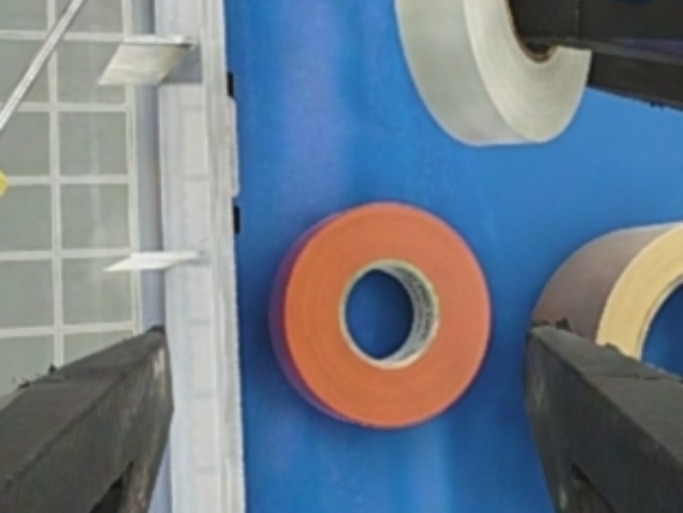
<question>Checking: how far is the surface at <498, 49> from my camera right now?</question>
<answer>It's about 10.0 inches away.</answer>
<question>Is the camera more than 10 inches away from the red tape roll at pixel <369, 387>?</question>
<answer>yes</answer>
<question>closest to cam between the surface at <544, 40> and the surface at <603, 293>?</question>
<answer>It looks like the surface at <544, 40> is nearer.</answer>
<question>Find the depth of the white tape roll at pixel <465, 86>.</question>
<answer>The depth is 9.9 inches.</answer>
<question>How far is the white tape roll at pixel <465, 86> away from the red tape roll at pixel <369, 387>?</question>
<answer>Approximately 6.1 inches.</answer>
